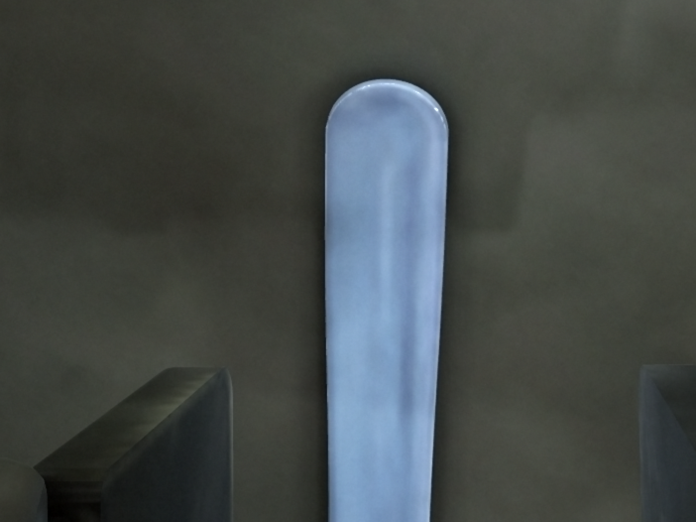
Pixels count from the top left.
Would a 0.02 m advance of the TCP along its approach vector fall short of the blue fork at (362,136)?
Yep
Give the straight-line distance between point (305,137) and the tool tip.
0.057 m
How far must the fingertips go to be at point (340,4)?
0.062 m
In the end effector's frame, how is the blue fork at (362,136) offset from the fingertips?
0.012 m to the left, 0.032 m up, 0.038 m forward
